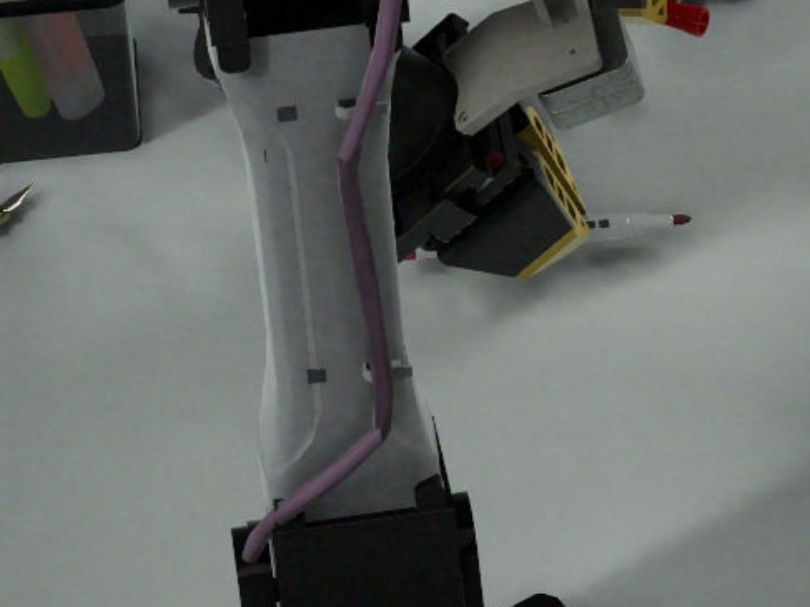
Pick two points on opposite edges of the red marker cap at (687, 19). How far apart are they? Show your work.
Physical size ≈ 2.0 cm
Edges: (667, 15), (708, 23)
Size in the image = sqrt((708 - 667)^2 + (23 - 15)^2) = 42 px
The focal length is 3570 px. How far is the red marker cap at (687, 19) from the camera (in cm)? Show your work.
Distance = focal length * physical size / size in the image = 3570 * 2.0 / 42 = 170.0 cm
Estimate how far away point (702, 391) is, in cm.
153.5
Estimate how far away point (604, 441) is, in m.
1.517
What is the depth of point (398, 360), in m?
1.242
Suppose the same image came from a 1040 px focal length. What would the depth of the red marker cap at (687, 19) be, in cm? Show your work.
Distance = focal length * physical size / size in the image = 1040 * 2.0 / 42 = 49.5 cm
